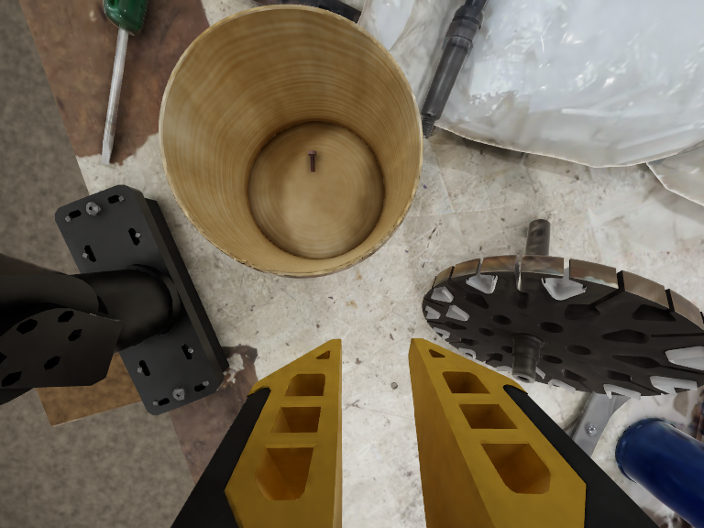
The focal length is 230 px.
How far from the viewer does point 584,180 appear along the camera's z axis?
0.794 feet

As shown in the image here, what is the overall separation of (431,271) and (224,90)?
8.82 inches

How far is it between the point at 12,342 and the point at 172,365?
134 mm

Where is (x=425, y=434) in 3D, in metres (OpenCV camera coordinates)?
(0.024, 0.055, 0.075)

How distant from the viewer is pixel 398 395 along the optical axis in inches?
9.84

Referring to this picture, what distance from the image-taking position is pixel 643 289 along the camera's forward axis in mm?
109

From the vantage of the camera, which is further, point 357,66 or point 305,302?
point 305,302

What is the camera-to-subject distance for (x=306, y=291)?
239 mm

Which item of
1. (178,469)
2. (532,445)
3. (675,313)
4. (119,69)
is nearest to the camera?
(532,445)

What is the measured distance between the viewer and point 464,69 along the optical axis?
0.191m

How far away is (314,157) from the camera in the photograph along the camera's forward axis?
8.70 inches

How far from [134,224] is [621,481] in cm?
57.3

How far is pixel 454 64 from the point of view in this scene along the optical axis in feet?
0.557

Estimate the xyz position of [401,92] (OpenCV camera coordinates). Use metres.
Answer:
(0.029, -0.101, 0.137)

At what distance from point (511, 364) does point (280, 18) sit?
0.304 m

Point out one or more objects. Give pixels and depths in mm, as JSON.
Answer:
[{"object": "dark grey rod", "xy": [471, 22], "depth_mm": 158}, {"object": "segmented disc", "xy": [640, 355], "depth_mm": 133}, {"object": "round tub", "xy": [321, 66], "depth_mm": 158}, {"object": "green handled screwdriver", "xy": [121, 18], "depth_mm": 199}]

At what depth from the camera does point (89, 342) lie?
0.125 m

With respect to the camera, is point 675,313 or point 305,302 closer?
point 675,313
